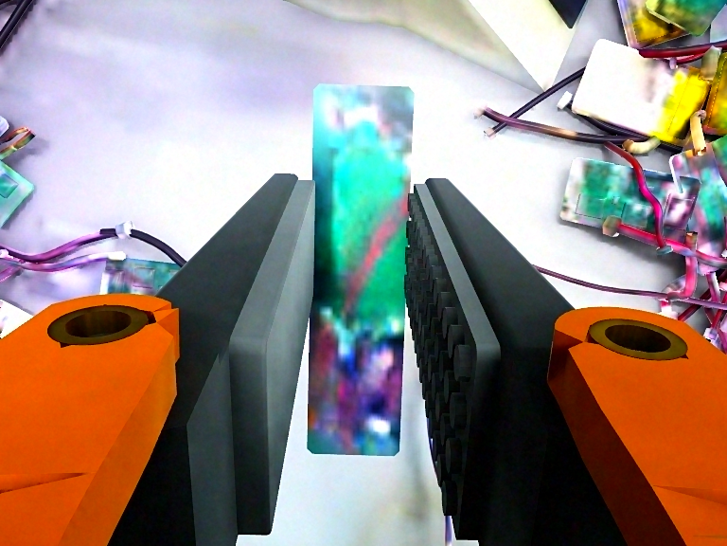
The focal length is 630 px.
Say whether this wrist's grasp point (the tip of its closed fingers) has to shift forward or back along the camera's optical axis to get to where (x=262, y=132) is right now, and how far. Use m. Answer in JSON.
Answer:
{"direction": "forward", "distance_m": 0.082}

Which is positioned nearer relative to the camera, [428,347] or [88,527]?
[88,527]

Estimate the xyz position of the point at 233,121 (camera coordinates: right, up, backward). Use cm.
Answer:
(-4.0, 4.7, -19.5)

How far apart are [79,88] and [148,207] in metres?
0.045

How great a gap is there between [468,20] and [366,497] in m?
0.136

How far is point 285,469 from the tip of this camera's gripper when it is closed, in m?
0.103

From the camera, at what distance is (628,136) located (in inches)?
6.96

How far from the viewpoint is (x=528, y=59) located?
0.173m

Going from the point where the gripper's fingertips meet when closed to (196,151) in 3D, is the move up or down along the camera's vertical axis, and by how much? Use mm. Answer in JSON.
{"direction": "up", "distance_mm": 32}

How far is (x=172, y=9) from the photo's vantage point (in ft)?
0.652

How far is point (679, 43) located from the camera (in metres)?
0.181

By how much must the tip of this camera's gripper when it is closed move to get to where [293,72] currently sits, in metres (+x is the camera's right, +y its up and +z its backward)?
(-0.021, 0.056, -0.082)

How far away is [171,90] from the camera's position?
197 millimetres

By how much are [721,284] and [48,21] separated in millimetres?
215

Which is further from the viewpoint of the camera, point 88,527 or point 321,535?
point 321,535

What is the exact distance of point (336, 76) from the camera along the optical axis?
0.192 m

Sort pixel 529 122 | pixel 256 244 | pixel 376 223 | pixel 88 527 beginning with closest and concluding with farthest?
pixel 88 527, pixel 256 244, pixel 376 223, pixel 529 122

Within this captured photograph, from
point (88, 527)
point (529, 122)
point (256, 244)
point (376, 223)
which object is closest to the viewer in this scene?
point (88, 527)

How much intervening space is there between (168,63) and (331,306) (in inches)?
4.91

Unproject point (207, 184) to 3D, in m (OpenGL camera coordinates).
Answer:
(-0.048, 0.027, -0.195)

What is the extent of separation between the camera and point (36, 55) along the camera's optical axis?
0.667ft

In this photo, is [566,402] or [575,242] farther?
[575,242]

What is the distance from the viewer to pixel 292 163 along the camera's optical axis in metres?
0.192

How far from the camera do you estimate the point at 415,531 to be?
18.3 cm

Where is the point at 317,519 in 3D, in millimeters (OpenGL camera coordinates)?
(-14, -73, -186)

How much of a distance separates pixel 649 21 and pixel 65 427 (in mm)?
189
